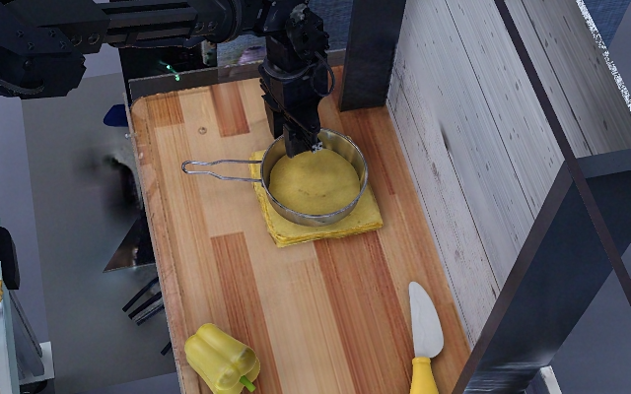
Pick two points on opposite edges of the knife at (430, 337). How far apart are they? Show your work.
Physical size: about 2.7 cm
Edges: (413, 338), (443, 337)
Size in the image = sqrt((443 - 413)^2 + (338 - 337)^2) = 30 px
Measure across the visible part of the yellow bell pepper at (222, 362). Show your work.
Physical size: about 4.6 cm
Edges: (204, 379), (243, 343)
Size in the image = sqrt((243 - 204)^2 + (379 - 343)^2) = 53 px
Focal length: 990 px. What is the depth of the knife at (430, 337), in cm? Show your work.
Distance from the camera = focal length * physical size / size in the image = 990 * 2.7 / 30 = 89.1 cm
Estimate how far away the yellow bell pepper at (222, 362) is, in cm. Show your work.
Distance from the camera = focal length * physical size / size in the image = 990 * 4.6 / 53 = 85.9 cm
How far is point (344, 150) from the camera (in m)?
0.957
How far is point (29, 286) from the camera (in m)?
1.466
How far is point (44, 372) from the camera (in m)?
1.309
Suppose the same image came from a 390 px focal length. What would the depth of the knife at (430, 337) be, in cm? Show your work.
Distance from the camera = focal length * physical size / size in the image = 390 * 2.7 / 30 = 35.1 cm
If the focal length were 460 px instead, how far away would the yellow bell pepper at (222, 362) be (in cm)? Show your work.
Distance from the camera = focal length * physical size / size in the image = 460 * 4.6 / 53 = 39.9 cm
